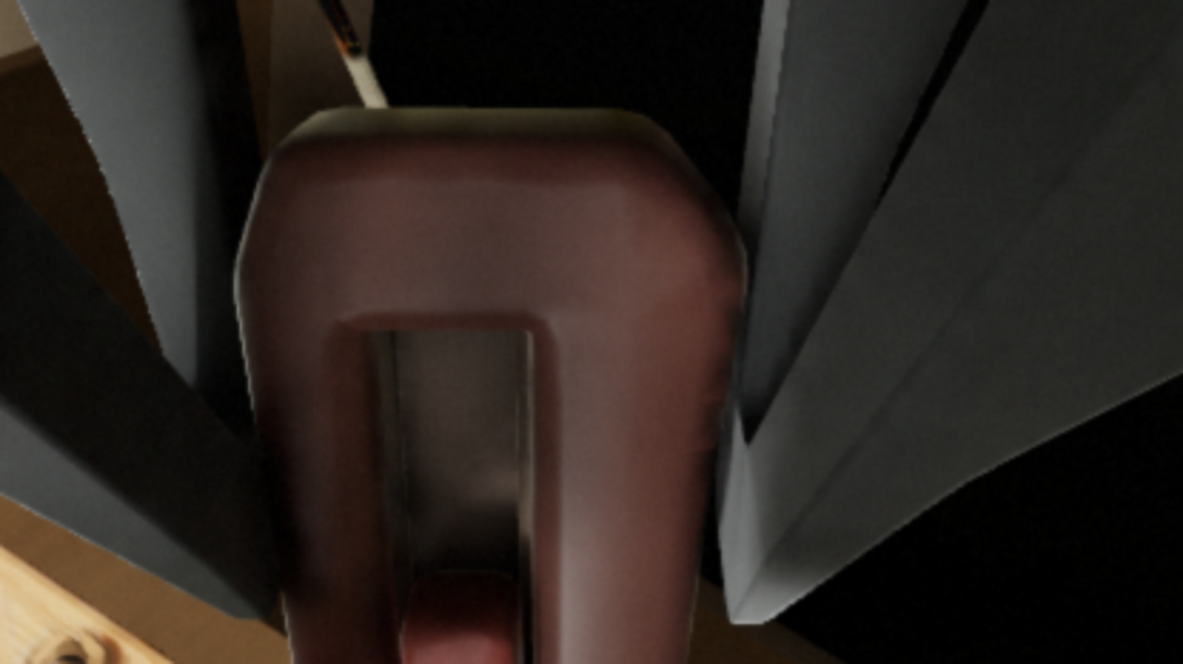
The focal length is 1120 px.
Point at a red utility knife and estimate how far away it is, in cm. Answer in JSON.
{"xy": [520, 306], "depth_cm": 7.6}
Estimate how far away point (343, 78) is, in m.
0.83
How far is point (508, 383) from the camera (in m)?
0.09
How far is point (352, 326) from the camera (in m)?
0.08
